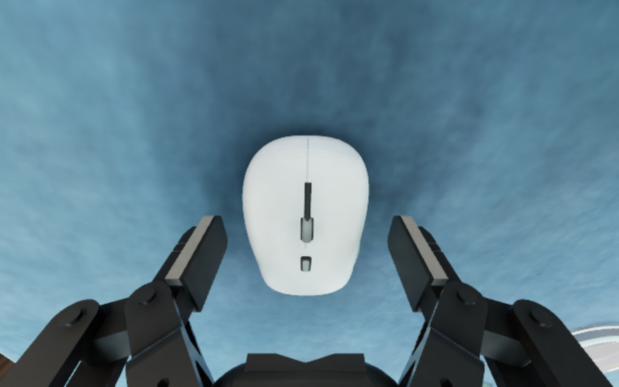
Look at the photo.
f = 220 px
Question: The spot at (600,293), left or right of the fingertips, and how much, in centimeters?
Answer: right: 22

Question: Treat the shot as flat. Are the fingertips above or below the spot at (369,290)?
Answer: Above.

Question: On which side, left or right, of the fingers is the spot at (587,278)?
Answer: right

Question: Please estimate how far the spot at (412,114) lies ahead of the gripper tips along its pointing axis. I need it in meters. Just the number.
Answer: 0.01

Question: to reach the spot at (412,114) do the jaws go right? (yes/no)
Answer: Yes.

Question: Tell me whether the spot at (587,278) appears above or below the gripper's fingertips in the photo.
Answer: Below.

